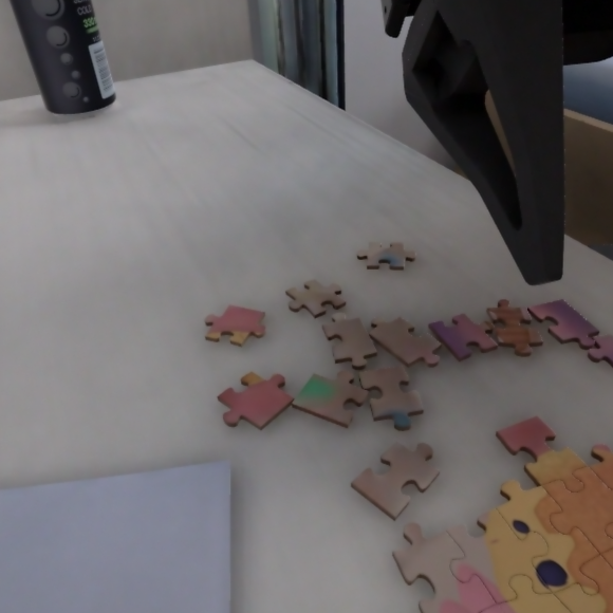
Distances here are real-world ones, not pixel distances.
* **Distance (the point at column 89, row 57, the point at column 395, row 115):** 137cm
* **nearest pick (the point at column 272, row 572, the point at column 342, row 7):** the point at column 272, row 572
* **greater camera distance (the point at column 0, row 470, the point at column 92, row 291):** the point at column 92, row 291
* **the point at column 92, row 291 to the point at column 449, row 285 straight line:** 15cm
* **the point at column 395, row 115 camera range:** 165cm
